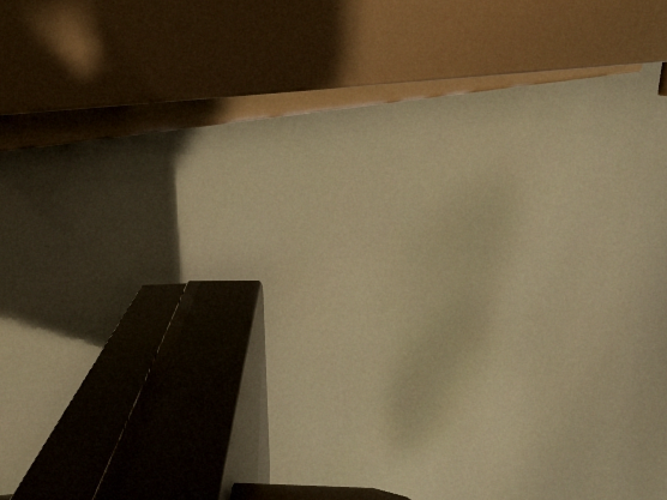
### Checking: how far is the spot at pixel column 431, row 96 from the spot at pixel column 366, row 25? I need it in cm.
The direct distance between the spot at pixel column 431, row 96 and the spot at pixel column 366, row 25 works out to 3.7 cm.

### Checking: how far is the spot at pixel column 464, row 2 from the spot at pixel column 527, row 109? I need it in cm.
The direct distance between the spot at pixel column 464, row 2 and the spot at pixel column 527, row 109 works out to 5.5 cm.

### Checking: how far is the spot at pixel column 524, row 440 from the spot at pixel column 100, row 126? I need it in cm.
The direct distance between the spot at pixel column 524, row 440 and the spot at pixel column 100, row 126 works out to 11.9 cm.

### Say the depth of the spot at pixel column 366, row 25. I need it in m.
The spot at pixel column 366, row 25 appears at a camera distance of 0.082 m.

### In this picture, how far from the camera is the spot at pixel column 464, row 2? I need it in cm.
The distance from the camera to the spot at pixel column 464, row 2 is 8.9 cm.

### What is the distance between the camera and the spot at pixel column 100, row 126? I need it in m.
The camera sees the spot at pixel column 100, row 126 at a depth of 0.083 m.

